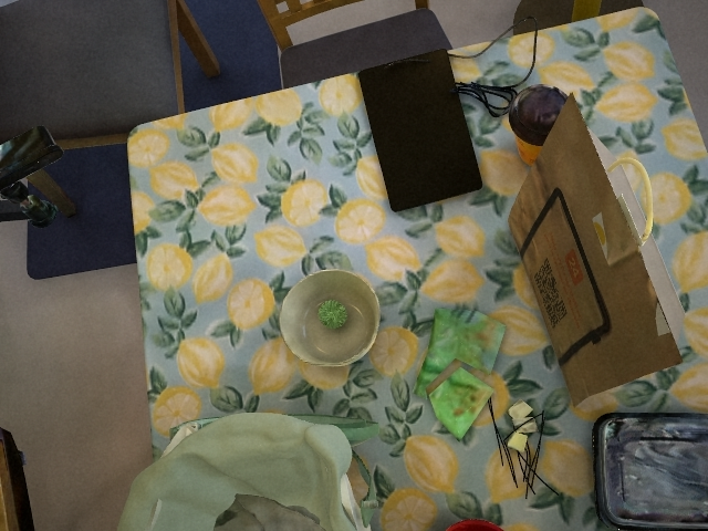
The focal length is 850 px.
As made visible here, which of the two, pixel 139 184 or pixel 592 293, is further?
pixel 139 184

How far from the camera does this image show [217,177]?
1396 millimetres

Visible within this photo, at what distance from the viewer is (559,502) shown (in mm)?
1146

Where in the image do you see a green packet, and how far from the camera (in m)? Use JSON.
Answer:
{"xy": [477, 339], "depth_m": 1.224}

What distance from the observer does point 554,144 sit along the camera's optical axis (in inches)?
39.99

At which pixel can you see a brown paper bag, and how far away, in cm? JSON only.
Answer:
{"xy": [607, 292], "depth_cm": 96.2}

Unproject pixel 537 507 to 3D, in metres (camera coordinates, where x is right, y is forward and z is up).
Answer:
(0.247, 1.148, -0.326)

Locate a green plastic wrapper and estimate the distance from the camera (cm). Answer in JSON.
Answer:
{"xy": [446, 402], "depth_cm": 120.0}

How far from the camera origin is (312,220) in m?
1.34

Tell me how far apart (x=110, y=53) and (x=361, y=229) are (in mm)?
858

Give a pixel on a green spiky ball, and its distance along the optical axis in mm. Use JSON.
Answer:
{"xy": [326, 311], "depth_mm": 1241}

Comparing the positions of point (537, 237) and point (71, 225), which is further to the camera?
point (71, 225)

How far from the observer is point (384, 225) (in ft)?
4.33

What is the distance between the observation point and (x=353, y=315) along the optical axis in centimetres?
127.3

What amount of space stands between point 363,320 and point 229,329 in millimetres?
209

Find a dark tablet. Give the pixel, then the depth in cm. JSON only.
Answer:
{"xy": [413, 111], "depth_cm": 137.0}

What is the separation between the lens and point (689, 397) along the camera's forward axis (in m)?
1.16

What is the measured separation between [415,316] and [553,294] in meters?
0.22

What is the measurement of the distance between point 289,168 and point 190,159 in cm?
17.1

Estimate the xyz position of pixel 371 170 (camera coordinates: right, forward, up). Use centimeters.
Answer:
(2.7, 135.6, 15.0)

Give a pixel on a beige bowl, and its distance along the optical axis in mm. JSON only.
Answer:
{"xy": [318, 349], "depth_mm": 1262}

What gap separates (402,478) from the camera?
1.19 metres

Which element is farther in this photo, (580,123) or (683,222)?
(683,222)
